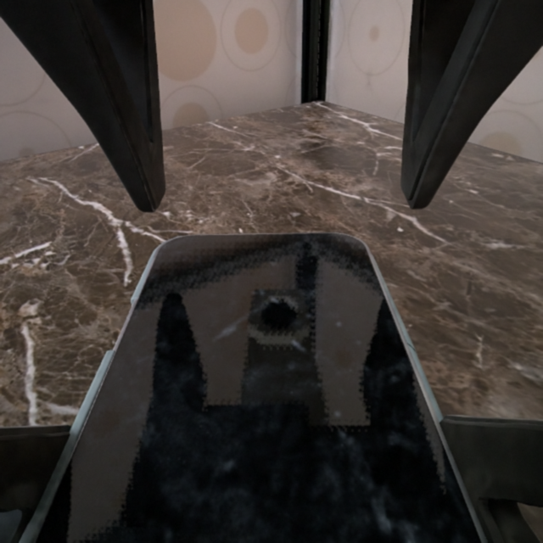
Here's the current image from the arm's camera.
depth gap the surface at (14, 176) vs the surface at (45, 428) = 35.7 cm
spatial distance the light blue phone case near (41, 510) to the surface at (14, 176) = 44.3 cm
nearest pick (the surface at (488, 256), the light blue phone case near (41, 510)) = the light blue phone case near (41, 510)
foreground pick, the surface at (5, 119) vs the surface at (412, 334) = the surface at (412, 334)
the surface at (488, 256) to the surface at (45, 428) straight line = 29.3 cm
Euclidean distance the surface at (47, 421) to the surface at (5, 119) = 45.6 cm
